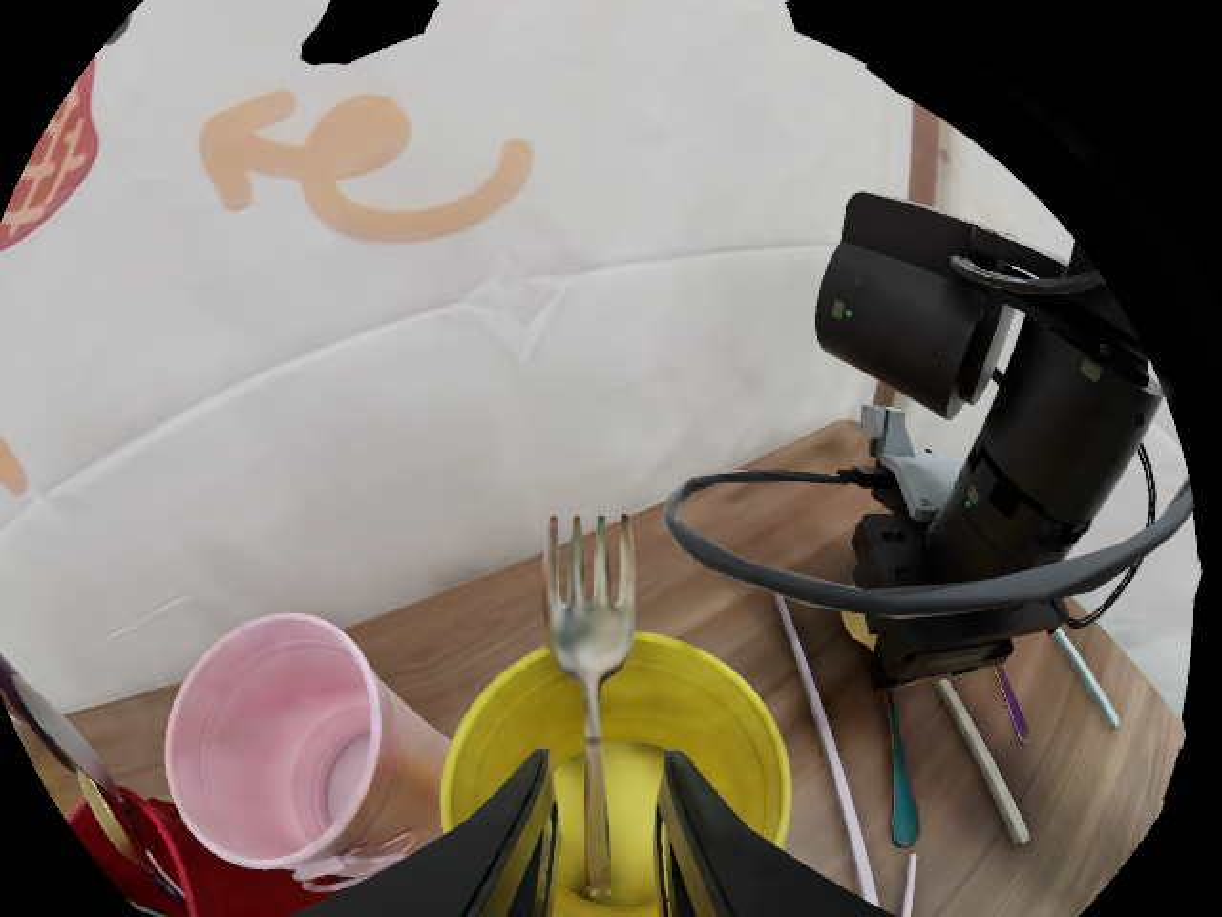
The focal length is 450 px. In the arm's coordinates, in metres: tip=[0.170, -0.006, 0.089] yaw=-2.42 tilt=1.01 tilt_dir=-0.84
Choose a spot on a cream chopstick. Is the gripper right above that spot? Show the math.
Cream chopstick: pixel (984, 753)
Where the gripper would land: (611, 818)
Offset right in the picture ≈ 0.205 m
Offset up in the picture ≈ -0.007 m, after correcting for the viewing angle (in raw pixels, the point is above the landing spot)
Picture right, in the arm's axes = (cos(yaw), sin(yaw)) = (cos(-2.42), sin(-2.42)) = (-0.751, -0.661)
Picture up, in the arm's axes = (-sin(yaw), cos(yaw)) = (0.661, -0.751)
Move = offset right × picture right + offset up × picture up = 0.205 × (-0.751, -0.661) + (-0.007) × (0.661, -0.751) = (-0.159, -0.130) m
Goal = tip + move = (0.170, -0.006) + (-0.159, -0.130) = (0.011, -0.136) m
Distance to move = √((-0.159)² + (-0.130)²) = 0.205 m
Lined up (within 0.02 m)? 0.205 ≥ 0.02, so no
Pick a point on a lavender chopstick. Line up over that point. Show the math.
Lavender chopstick: pixel (818, 713)
Where the gripper would land: (611, 818)
Offset right in the picture ≈ 0.106 m
Offset up in the picture ≈ 0.044 m
Picture right, in the arm's axes = (cos(yaw), sin(yaw)) = (cos(-2.42), sin(-2.42)) = (-0.751, -0.661)
Picture up, in the arm's axes = (-sin(yaw), cos(yaw)) = (0.661, -0.751)
Move = offset right × picture right + offset up × picture up = 0.106 × (-0.751, -0.661) + 0.044 × (0.661, -0.751) = (-0.051, -0.103) m
Goal = tip + move = (0.170, -0.006) + (-0.051, -0.103) = (0.119, -0.109) m
Distance to move = √((-0.051)² + (-0.103)²) = 0.115 m
Lined up to begin with (within 0.02 m)? 0.115 ≥ 0.02, so no
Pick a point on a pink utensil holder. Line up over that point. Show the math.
Pink utensil holder: pixel (325, 786)
Where the gripper would land: (611, 818)
Offset right in the picture ≈ -0.145 m
Offset up in the picture ≈ -0.007 m, after correcting for the viewing angle (in raw pixels, the point is above the landing spot)
Picture right, in the arm's axes = (cos(yaw), sin(yaw)) = (cos(-2.42), sin(-2.42)) = (-0.751, -0.661)
Picture up, in the arm's axes = (-sin(yaw), cos(yaw)) = (0.661, -0.751)
Move = offset right × picture right + offset up × picture up = -0.145 × (-0.751, -0.661) + (-0.007) × (0.661, -0.751) = (0.104, 0.101) m
Goal = tip + move = (0.170, -0.006) + (0.104, 0.101) = (0.274, 0.095) m
Distance to move = √(0.104² + 0.101²) = 0.145 m
Lined up to begin with (within 0.02 m)? 0.145 ≥ 0.02, so no
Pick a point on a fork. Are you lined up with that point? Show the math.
Fork: pixel (598, 650)
Where the gripper would land: (611, 818)
Offset right in the picture ≈ -0.002 m
Offset up in the picture ≈ 0.037 m
Picture right, in the arm's axes = (cos(yaw), sin(yaw)) = (cos(-2.42), sin(-2.42)) = (-0.751, -0.661)
Picture up, in the arm's axes = (-sin(yaw), cos(yaw)) = (0.661, -0.751)
Move = offset right × picture right + offset up × picture up = -0.002 × (-0.751, -0.661) + 0.037 × (0.661, -0.751) = (0.026, -0.026) m
Goal = tip + move = (0.170, -0.006) + (0.026, -0.026) = (0.196, -0.032) m
Distance to move = √(0.026² + (-0.026)²) = 0.037 m
Lined up (within 0.02 m)? 0.037 ≥ 0.02, so no
